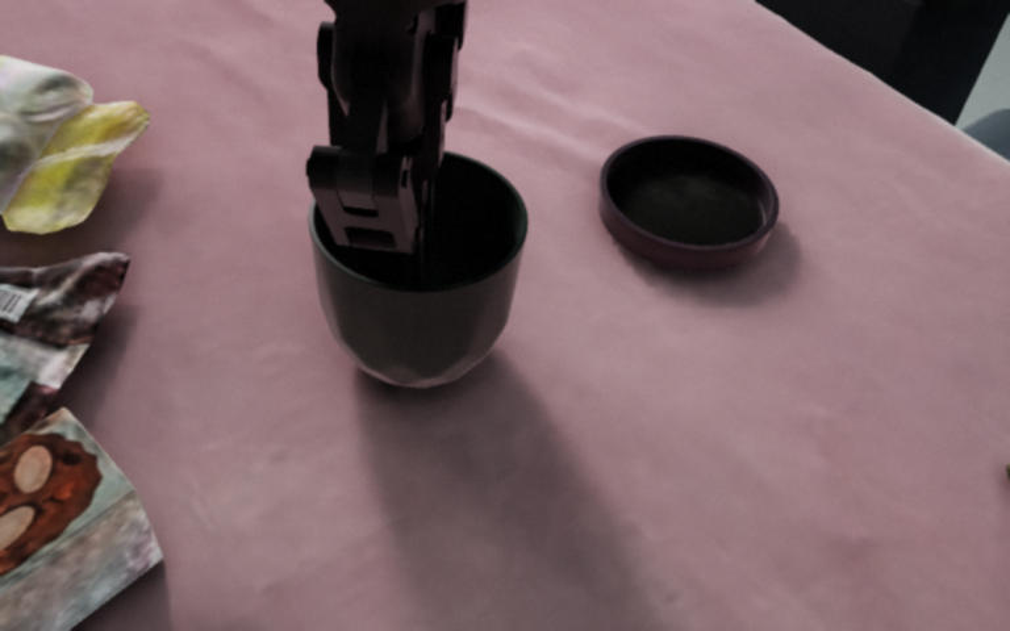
Q: I'm curious how wide the dish is.
A: About 3.2 inches across.
Q: Let me know the depth of the dish.
A: Its depth is about 19.0 inches.
